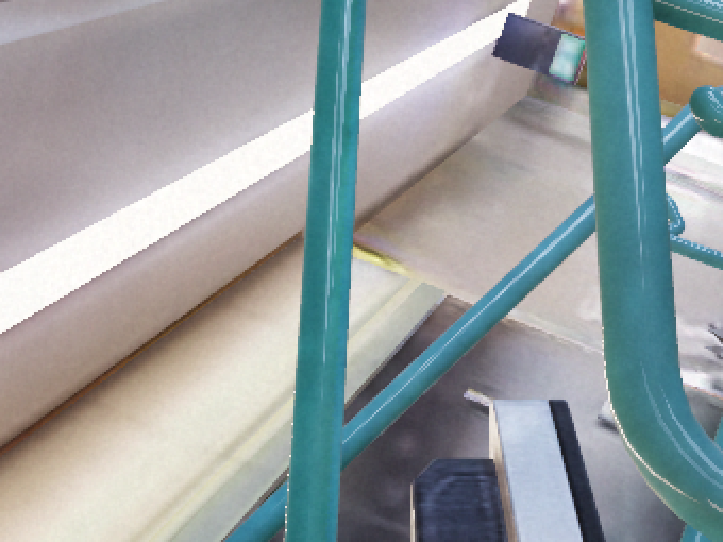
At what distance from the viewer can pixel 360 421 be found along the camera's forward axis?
49.7cm

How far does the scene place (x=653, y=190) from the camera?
0.699 ft

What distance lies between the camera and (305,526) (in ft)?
1.047

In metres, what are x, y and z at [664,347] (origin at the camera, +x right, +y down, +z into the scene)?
(0.033, 0.008, 0.205)

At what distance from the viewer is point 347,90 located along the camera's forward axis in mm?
357

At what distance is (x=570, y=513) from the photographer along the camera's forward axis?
0.138 meters

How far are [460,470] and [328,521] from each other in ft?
0.554

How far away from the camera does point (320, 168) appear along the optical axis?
0.350 meters

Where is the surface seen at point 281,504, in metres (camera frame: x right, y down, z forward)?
(-0.021, 0.061, 0.485)

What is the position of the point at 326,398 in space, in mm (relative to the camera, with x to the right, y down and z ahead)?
(-6, 22, 330)

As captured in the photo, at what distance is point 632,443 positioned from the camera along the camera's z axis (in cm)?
20.2

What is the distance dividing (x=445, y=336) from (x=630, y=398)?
12.13 inches

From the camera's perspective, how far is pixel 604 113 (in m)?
0.218

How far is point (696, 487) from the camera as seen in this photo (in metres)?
0.198
